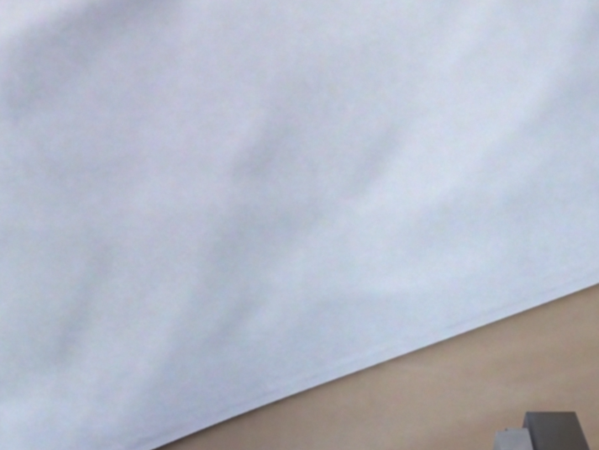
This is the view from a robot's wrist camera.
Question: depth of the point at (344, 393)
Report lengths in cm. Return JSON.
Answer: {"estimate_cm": 29.3}

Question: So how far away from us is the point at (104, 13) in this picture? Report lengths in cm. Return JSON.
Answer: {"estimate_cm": 22.5}

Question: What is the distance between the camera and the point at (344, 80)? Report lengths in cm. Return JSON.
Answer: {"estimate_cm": 23.6}

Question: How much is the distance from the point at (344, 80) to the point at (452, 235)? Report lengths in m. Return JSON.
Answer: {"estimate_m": 0.044}

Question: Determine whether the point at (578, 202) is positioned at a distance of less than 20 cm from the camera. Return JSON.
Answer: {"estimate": false}

